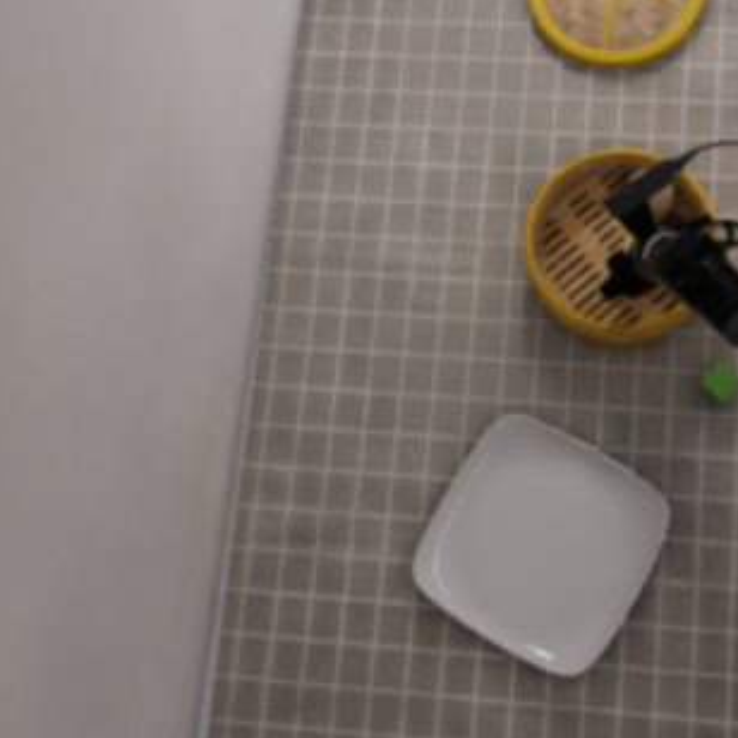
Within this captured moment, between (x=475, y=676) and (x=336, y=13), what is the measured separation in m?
0.830

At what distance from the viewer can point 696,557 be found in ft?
5.223

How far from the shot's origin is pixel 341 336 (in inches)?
67.99

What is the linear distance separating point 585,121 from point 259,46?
15.71 inches

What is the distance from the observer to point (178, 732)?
161.2 cm

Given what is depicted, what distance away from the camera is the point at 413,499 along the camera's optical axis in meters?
1.669

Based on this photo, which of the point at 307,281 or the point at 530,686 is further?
the point at 307,281

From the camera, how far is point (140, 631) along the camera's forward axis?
1.472 metres

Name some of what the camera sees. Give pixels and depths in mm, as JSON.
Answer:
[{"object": "white square plate", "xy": [533, 535], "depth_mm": 1626}]

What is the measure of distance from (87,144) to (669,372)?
0.730 metres

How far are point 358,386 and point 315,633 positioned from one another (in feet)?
0.931

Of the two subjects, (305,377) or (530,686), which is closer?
(530,686)

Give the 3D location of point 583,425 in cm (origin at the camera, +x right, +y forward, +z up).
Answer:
(24.5, 164.7, -6.4)

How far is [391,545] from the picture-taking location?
1663 millimetres

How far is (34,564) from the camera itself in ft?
4.017

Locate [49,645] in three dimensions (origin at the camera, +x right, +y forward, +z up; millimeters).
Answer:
(-268, 1267, -232)

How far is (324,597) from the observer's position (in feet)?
5.467
